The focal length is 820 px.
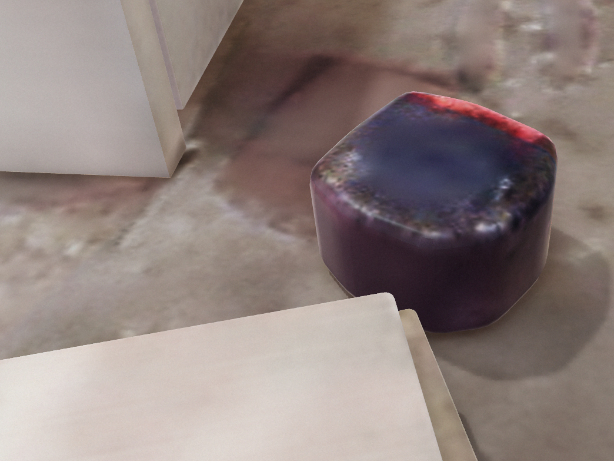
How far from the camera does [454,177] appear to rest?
22.0cm

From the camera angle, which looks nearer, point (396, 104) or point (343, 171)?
point (343, 171)

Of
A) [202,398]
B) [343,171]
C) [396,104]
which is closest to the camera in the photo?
[202,398]

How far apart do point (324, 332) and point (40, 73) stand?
161mm

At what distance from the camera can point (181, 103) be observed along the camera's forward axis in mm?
295

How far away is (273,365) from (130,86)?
14.3 centimetres

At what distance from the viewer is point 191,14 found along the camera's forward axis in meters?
0.30

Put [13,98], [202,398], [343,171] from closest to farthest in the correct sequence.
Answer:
1. [202,398]
2. [343,171]
3. [13,98]

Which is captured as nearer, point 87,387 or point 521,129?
point 87,387

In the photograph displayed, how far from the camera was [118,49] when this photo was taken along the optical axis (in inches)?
10.25

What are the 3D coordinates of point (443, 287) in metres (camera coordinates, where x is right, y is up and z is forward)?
(0.035, -0.015, 0.212)

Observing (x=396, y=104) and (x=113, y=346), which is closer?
(x=113, y=346)

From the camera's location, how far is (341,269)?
0.24 metres

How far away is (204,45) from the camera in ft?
1.03

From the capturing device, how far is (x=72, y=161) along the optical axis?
297 millimetres

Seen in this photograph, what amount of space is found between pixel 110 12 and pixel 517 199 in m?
0.14

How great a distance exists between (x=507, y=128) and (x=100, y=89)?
0.13 meters

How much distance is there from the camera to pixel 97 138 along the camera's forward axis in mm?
287

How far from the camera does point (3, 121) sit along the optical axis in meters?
0.29

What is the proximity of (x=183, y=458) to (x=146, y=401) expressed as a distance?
0.051ft

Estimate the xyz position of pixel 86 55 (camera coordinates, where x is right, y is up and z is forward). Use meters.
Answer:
(-0.071, 0.056, 0.264)

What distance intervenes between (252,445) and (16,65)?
0.18 m

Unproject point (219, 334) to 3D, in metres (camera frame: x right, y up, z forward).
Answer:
(-0.018, -0.021, 0.165)
